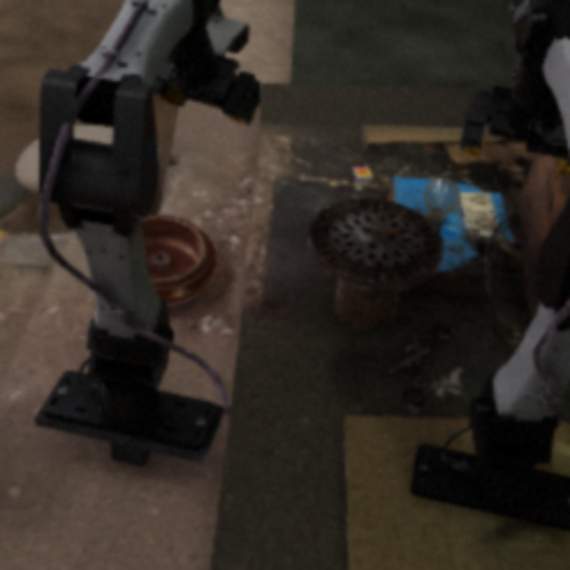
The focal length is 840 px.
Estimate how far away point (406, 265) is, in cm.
110.7
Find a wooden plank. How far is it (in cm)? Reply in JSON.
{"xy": [371, 137], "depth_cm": 155.7}
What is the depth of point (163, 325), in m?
0.968
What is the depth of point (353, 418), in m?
1.045
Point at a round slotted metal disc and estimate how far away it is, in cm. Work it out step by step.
Position in the image: (351, 223)
Endpoints: (308, 245), (444, 245)
Size in the image = 444 - 308 = 136 px
Actual size ≈ 19.2 cm
Depth = focal length × actual size / size in the image = 840 × 19.2 / 136 = 118.6 cm
